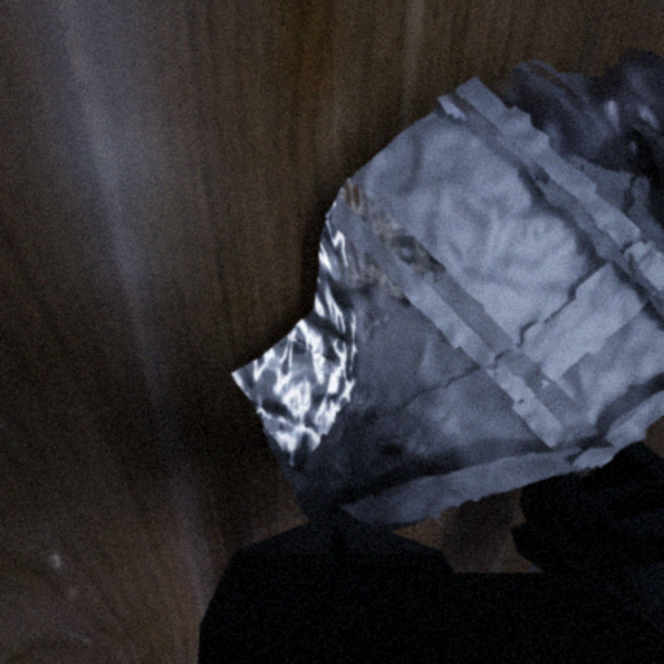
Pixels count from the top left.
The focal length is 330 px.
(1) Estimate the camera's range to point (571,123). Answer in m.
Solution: Its depth is about 0.107 m.
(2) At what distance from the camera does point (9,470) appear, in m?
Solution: The camera is 0.121 m from point (9,470).
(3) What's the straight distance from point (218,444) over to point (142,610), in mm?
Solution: Approximately 104 mm.
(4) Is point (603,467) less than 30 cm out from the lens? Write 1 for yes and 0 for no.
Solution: 1
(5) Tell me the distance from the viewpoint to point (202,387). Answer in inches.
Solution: Around 5.5 in.
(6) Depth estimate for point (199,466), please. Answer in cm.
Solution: 15.4 cm or so.
